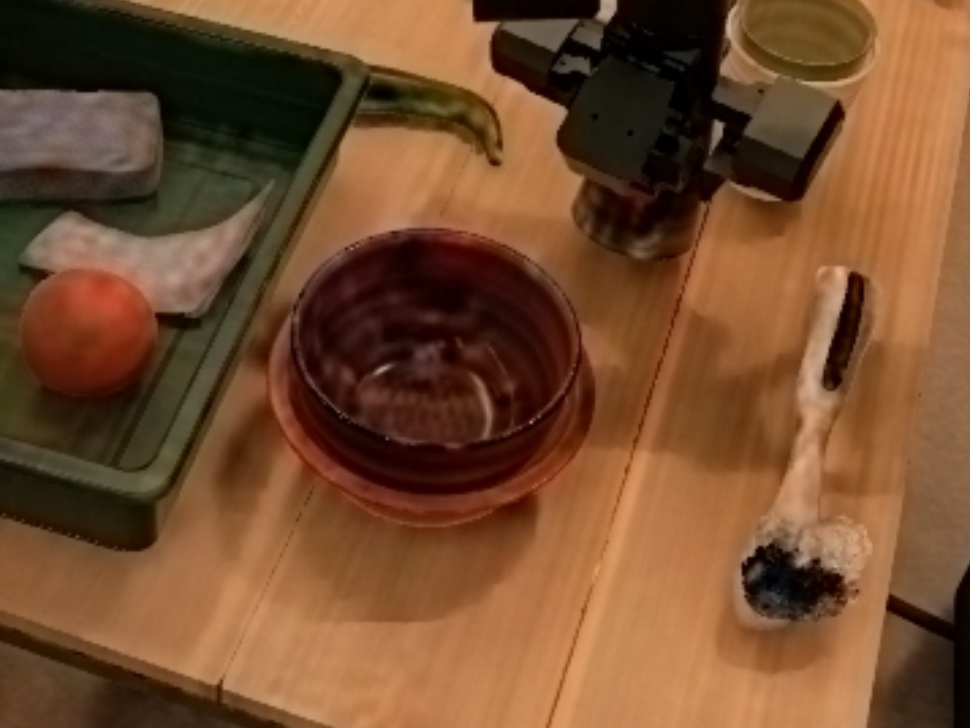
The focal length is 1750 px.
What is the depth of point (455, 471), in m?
0.815
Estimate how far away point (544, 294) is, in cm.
88.5
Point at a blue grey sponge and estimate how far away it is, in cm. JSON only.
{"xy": [107, 161], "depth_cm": 100.7}
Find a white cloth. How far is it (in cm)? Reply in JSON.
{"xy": [169, 283], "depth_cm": 97.1}
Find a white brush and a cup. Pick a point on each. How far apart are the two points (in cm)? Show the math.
White brush: pixel (843, 324), depth ≈ 97.8 cm
Cup: pixel (819, 44), depth ≈ 106.6 cm
Offset in the image plane ≈ 16.0 cm
Depth offset = 106.6 − 97.8 = 8.8 cm
Total distance = √(offset in the image plane² + depth offset²) = √(16.0² + 8.8²) = 18.3 cm
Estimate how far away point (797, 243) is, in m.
1.053
